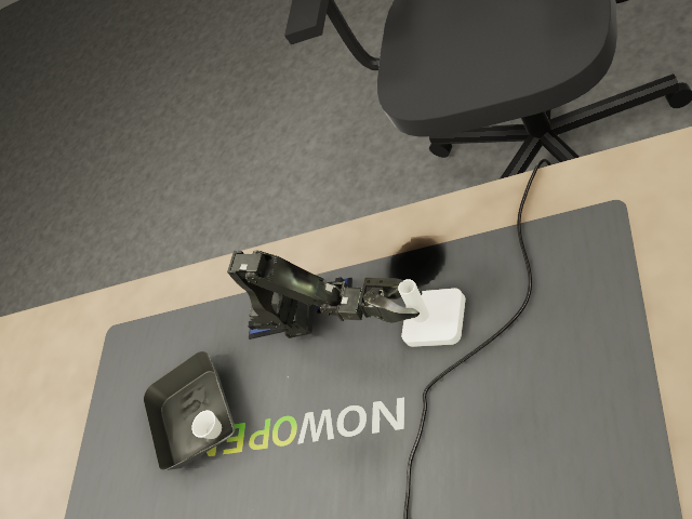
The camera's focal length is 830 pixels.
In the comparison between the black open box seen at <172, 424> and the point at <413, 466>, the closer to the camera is the point at <413, 466>.
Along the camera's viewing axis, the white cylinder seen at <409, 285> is 95 cm out.
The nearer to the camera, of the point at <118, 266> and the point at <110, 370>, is the point at <110, 370>.
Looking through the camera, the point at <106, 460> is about 117 cm away.
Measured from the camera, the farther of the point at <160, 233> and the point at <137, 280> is the point at <160, 233>.
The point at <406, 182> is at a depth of 222 cm.
